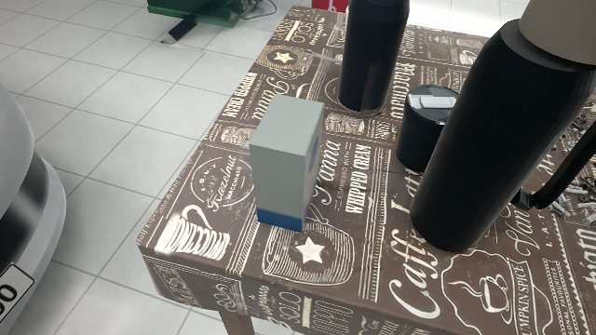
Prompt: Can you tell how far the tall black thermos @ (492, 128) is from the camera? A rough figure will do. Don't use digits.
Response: thirty centimetres

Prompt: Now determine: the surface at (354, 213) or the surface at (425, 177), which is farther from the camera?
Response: the surface at (354, 213)

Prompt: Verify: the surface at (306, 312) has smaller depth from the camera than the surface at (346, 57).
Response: yes

